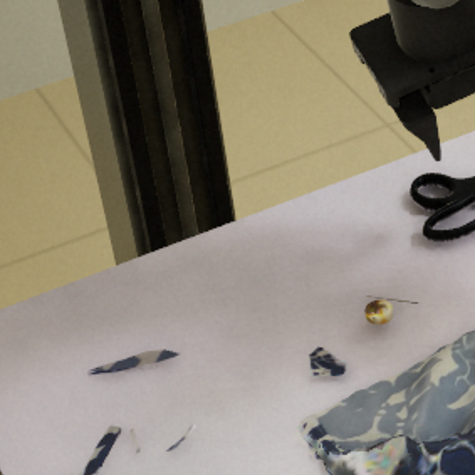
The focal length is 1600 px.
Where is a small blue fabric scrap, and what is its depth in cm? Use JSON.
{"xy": [336, 368], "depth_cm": 99.7}
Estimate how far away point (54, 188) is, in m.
2.524
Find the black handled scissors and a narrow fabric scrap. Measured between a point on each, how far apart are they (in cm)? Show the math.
Black handled scissors: at (467, 190), depth ≈ 111.5 cm
Narrow fabric scrap: at (131, 363), depth ≈ 101.2 cm
Gap across the image ≈ 24.6 cm
Depth gap = 111.5 − 101.2 = 10.3 cm
Straight-line distance = √(gap across the image² + depth gap²) = √(24.6² + 10.3²) = 26.7 cm
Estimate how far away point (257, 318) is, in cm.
104.2
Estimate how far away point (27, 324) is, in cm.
104.9
